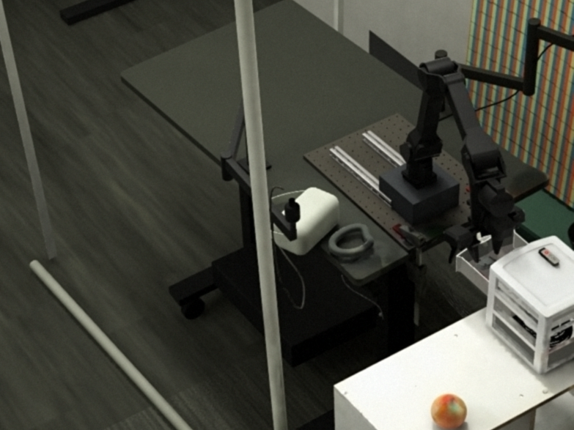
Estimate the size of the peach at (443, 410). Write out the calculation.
Actual size ≈ 7.5 cm
Edges: (430, 410), (466, 410)
Size in the image = 466 - 430 = 36 px
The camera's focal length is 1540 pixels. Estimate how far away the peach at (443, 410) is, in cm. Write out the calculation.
Distance = focal length · actual size / size in the image = 1540 · 7.5 / 36 = 320.8 cm
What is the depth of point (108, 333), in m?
4.704
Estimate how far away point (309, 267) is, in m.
4.567
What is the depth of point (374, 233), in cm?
376.1
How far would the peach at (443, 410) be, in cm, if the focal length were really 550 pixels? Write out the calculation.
Distance = focal length · actual size / size in the image = 550 · 7.5 / 36 = 114.6 cm
